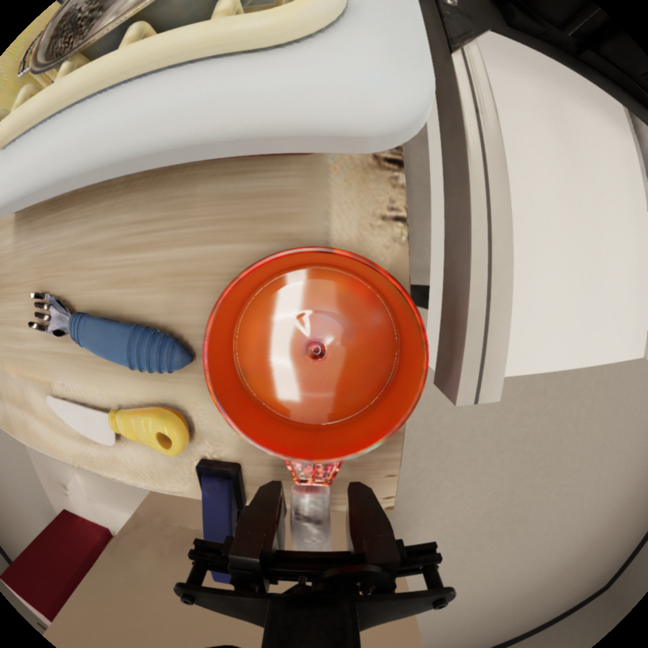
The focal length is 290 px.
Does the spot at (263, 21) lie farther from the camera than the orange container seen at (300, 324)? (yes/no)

No

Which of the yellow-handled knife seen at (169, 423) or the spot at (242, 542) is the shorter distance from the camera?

The spot at (242, 542)

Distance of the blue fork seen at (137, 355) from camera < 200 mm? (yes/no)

Yes

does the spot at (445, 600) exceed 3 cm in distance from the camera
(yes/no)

Yes

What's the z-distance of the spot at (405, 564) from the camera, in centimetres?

8.0 cm

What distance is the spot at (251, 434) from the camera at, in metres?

0.116 m

